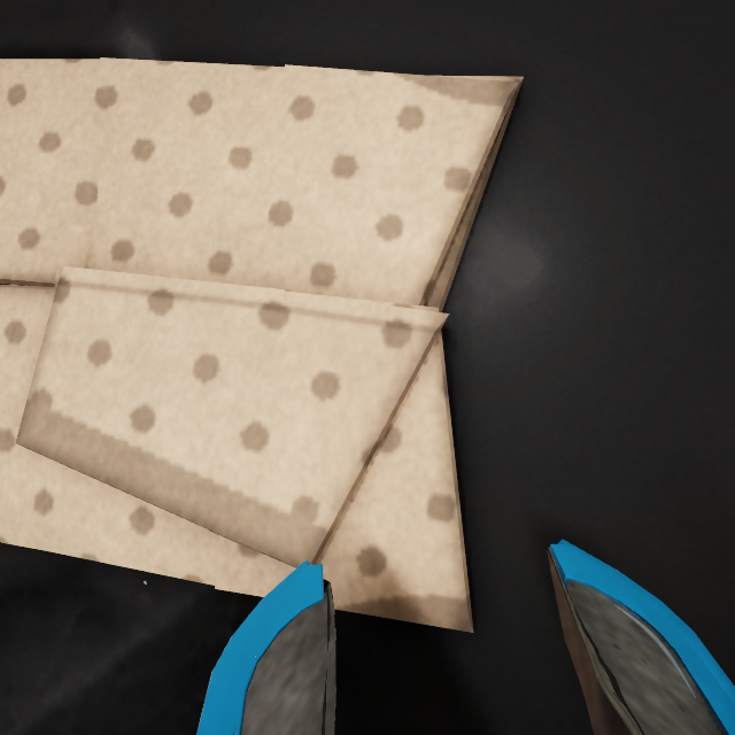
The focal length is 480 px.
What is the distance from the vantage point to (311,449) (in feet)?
0.448

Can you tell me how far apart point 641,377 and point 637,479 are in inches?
1.18

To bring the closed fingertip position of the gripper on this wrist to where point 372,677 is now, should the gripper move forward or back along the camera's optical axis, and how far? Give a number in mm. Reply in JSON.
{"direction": "forward", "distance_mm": 39}

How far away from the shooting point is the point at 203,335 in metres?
0.142

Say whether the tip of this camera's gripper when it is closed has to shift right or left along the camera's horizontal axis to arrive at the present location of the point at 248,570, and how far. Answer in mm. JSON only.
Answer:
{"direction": "left", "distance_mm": 50}

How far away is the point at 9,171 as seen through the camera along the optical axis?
0.169m

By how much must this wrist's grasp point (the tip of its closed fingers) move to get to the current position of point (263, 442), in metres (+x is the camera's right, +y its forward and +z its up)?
(-0.045, 0.031, 0.025)

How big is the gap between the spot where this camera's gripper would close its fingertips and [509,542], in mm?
46

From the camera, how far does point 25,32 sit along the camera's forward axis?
18.5 cm

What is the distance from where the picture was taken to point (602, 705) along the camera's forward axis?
75 mm

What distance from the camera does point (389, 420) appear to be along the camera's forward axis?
0.136 m

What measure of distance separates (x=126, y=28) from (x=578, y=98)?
0.542ft

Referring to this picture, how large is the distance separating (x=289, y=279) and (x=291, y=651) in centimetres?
10.5

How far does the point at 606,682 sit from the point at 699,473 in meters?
0.088

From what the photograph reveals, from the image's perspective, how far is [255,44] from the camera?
0.171 metres

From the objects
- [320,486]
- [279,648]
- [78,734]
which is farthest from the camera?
[78,734]

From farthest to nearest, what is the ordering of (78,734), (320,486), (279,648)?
(78,734) > (320,486) > (279,648)

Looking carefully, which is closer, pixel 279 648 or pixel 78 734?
pixel 279 648

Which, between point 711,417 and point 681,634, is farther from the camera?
point 711,417

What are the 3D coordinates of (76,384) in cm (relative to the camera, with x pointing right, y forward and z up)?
(-9.1, 14.8, -0.5)

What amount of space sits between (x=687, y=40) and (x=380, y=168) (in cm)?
10.3

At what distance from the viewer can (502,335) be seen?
0.149 m

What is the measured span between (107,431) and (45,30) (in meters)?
0.161

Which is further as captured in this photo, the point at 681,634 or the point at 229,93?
the point at 229,93

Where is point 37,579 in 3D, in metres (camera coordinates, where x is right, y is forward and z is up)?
(-0.113, 0.163, -0.073)

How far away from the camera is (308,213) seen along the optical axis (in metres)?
0.152

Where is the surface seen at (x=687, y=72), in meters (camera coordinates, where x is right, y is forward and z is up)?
(0.099, 0.148, 0.091)
